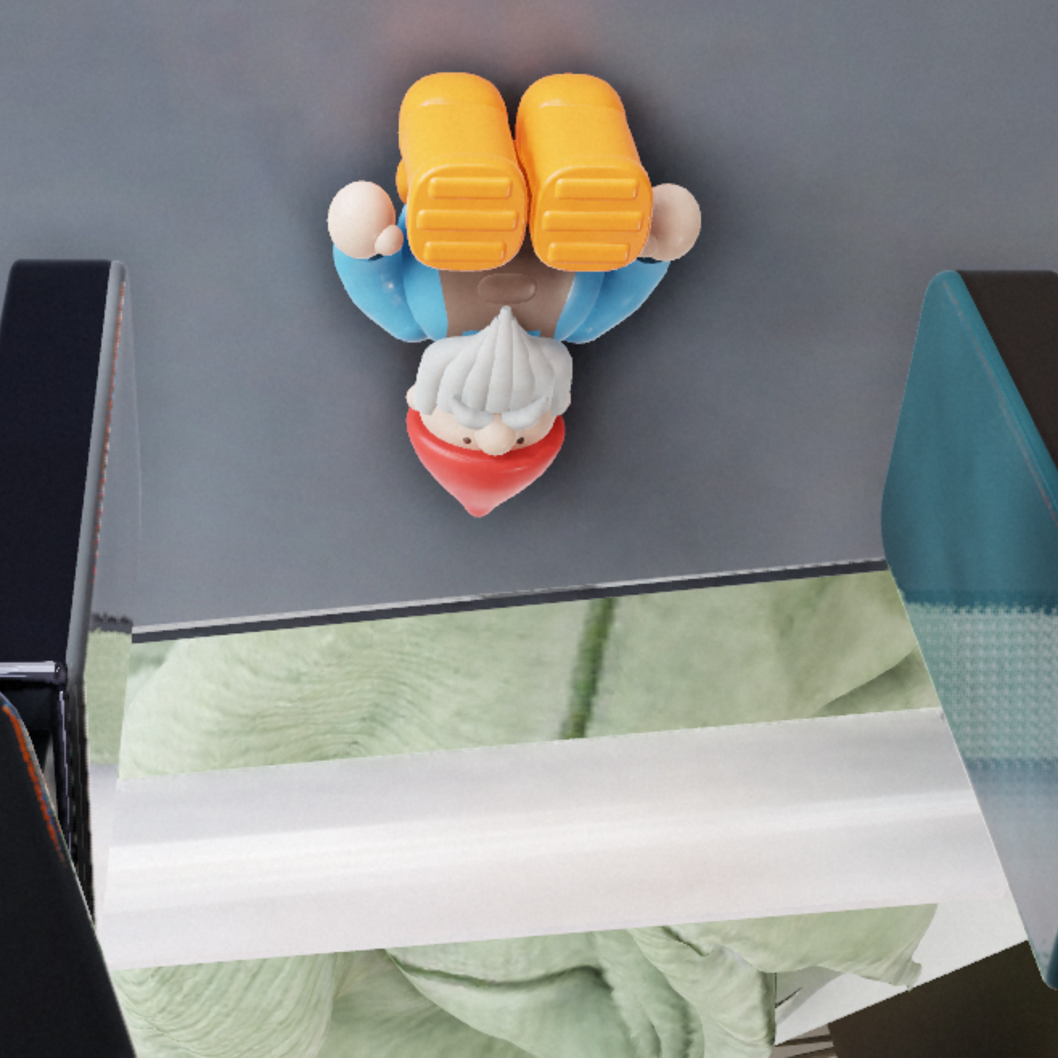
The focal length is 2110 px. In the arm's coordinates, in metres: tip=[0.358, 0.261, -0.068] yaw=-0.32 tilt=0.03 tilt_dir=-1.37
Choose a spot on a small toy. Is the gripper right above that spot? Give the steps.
Small toy: pixel (590, 224)
Where the gripper would land: (491, 243)
Offset right in the image ≈ 0.004 m
Offset up in the image ≈ 0.006 m
Image right, in the arm's axes = (cos(yaw), sin(yaw)) = (cos(-0.32), sin(-0.32)) = (0.949, -0.315)
Image up, in the arm's axes = (-sin(yaw), cos(yaw)) = (0.315, 0.949)
Move = offset right × image right + offset up × image up = 0.004 × (0.949, -0.315) + 0.006 × (0.315, 0.949) = (0.006, 0.004) m
Target = tip + move = (0.358, 0.261) + (0.006, 0.004) = (0.364, 0.265) m
Distance to move = √(0.006² + 0.004²) = 0.007 m
Lined up (within 0.02 m)? 0.007 < 0.02, so yes
